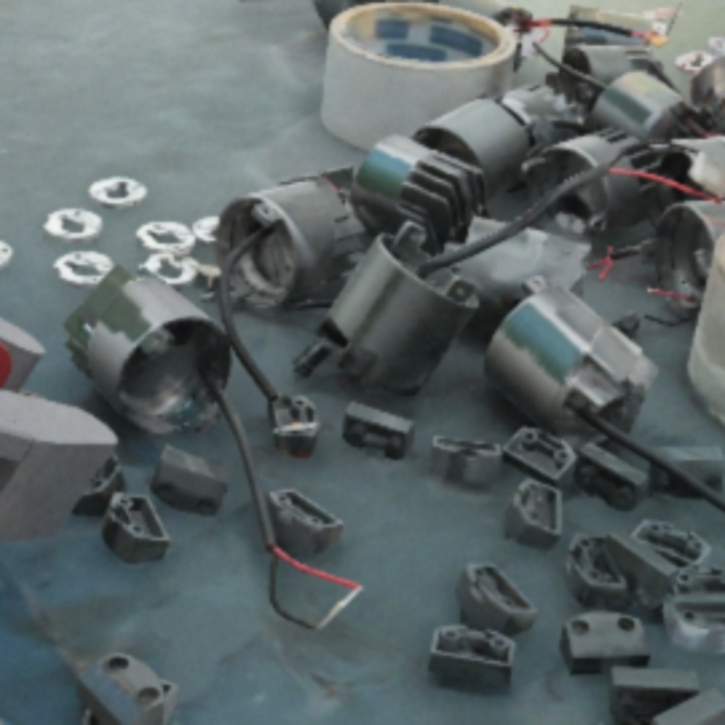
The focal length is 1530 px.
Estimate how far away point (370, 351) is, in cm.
54.2
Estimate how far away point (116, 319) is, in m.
0.517
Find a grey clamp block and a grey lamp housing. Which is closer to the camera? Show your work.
Grey clamp block: pixel (485, 592), depth ≈ 45.8 cm
Grey lamp housing: pixel (183, 373), depth ≈ 54.0 cm
Comparison: 45.8 < 54.0
Closer: grey clamp block
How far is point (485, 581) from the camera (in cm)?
45.9
